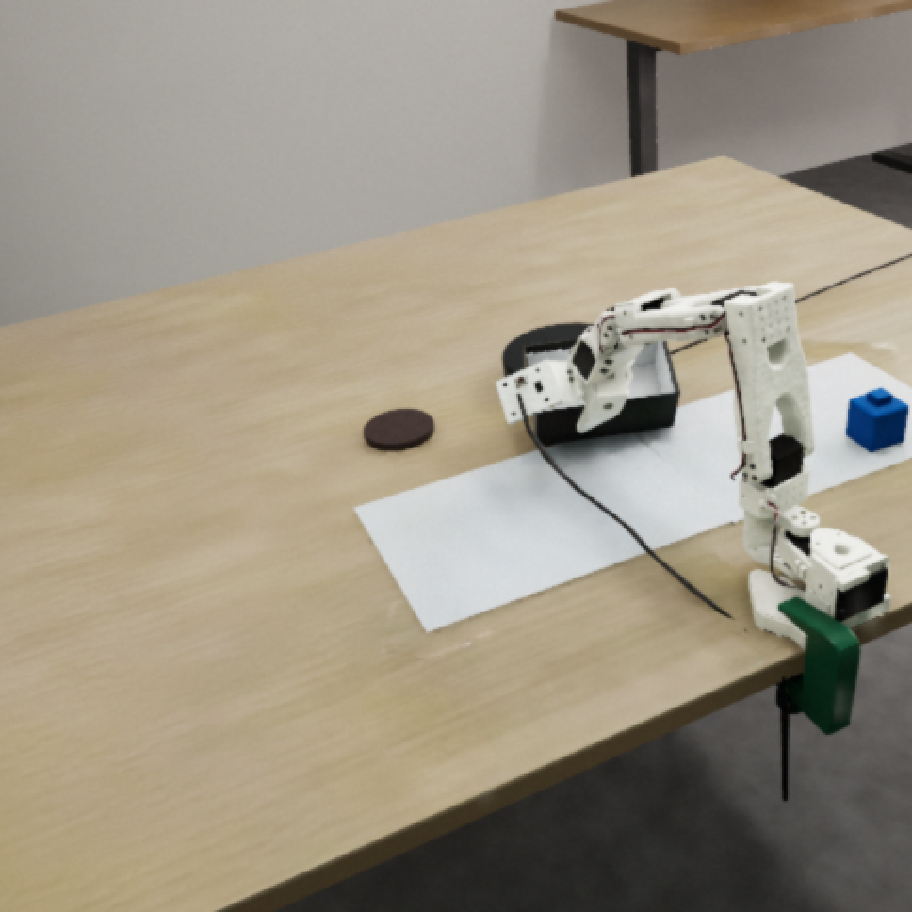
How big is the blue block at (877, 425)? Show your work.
True size ≈ 6.1 cm
Edge pixels: (877, 388), (877, 450)
Size in the image = 450 - 388 = 62 px
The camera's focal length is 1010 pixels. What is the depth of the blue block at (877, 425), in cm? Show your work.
Depth = focal length × true size / size in the image = 1010 × 6.1 / 62 = 99.4 cm
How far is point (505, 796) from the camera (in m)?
0.71
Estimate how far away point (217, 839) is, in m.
0.68
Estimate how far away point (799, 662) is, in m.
0.79
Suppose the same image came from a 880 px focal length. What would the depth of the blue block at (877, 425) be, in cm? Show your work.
Depth = focal length × true size / size in the image = 880 × 6.1 / 62 = 86.6 cm
